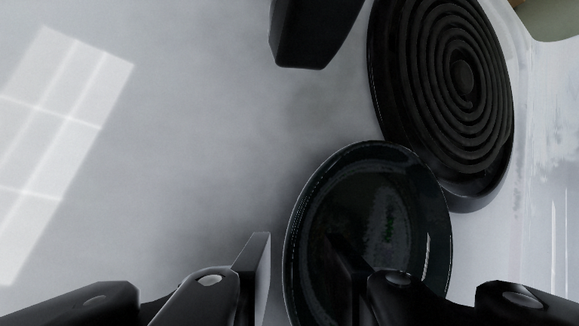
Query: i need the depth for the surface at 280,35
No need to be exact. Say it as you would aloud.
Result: six centimetres
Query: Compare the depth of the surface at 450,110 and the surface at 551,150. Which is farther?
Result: the surface at 551,150
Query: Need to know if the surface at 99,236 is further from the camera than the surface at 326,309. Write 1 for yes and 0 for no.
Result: 0
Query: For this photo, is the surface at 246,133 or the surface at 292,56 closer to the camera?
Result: the surface at 292,56
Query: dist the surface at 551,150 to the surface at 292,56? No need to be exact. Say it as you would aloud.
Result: thirty-nine centimetres
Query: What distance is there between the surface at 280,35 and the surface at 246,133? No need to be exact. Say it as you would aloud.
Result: five centimetres
